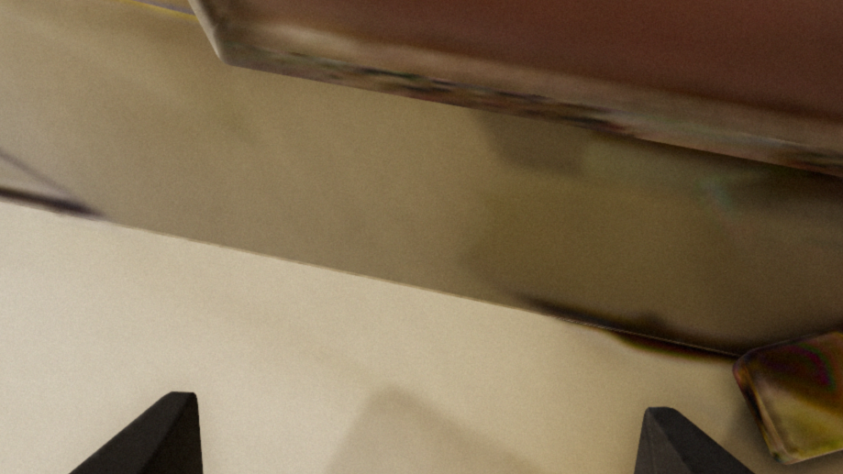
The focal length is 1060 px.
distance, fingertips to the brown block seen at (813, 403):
5.7 centimetres
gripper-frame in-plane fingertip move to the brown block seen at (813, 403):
5.1 centimetres to the right, 1.2 centimetres down
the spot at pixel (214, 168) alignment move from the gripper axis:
3.1 centimetres to the left, 0.5 centimetres up
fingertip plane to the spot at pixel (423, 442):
2.3 centimetres
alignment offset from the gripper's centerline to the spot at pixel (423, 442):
0.1 centimetres to the right, 2.0 centimetres down
